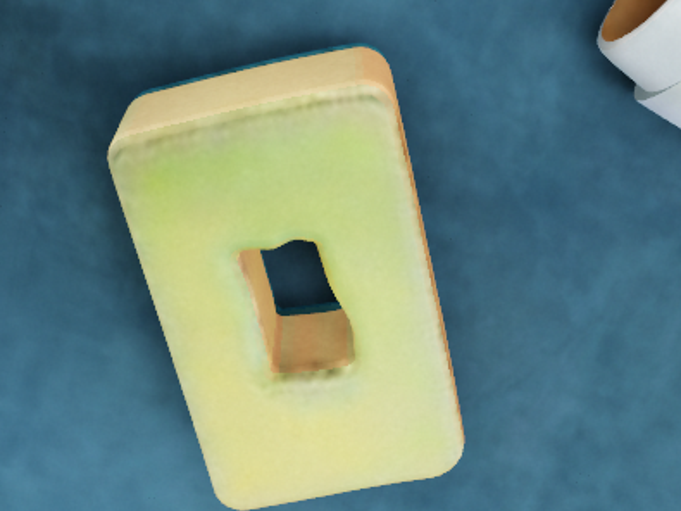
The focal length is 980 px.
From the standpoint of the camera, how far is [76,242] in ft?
0.904

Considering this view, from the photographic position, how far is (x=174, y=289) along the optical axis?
0.805ft

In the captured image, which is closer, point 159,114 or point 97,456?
point 159,114

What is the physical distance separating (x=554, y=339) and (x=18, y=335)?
158mm

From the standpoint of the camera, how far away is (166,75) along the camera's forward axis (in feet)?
0.848

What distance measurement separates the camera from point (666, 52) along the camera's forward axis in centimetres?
22.6

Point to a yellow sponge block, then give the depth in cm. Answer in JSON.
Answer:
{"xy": [304, 387], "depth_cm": 25.7}

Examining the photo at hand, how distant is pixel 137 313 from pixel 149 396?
2.8cm

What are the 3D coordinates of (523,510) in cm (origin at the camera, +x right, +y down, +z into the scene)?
(5.8, 8.1, 31.3)

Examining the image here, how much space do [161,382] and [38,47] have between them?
0.103m

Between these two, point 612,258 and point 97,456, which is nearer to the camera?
point 612,258

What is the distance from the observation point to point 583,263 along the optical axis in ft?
0.925

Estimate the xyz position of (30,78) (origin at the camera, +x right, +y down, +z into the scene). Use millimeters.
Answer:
(-82, -47, 258)

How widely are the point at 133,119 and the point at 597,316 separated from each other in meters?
0.144

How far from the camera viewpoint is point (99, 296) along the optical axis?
0.925 ft

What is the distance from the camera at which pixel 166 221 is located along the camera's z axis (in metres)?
0.239

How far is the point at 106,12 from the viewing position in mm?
252

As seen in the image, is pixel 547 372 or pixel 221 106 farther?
pixel 547 372
